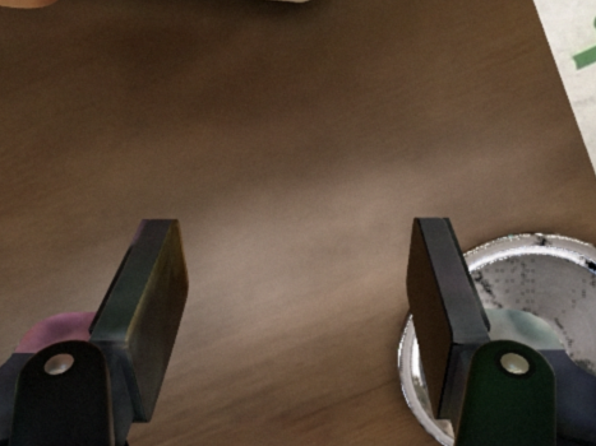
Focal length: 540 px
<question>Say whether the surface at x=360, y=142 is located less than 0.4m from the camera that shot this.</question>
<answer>Yes</answer>
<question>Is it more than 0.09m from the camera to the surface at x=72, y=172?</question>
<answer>Yes</answer>
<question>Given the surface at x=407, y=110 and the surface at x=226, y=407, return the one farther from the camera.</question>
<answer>The surface at x=226, y=407</answer>
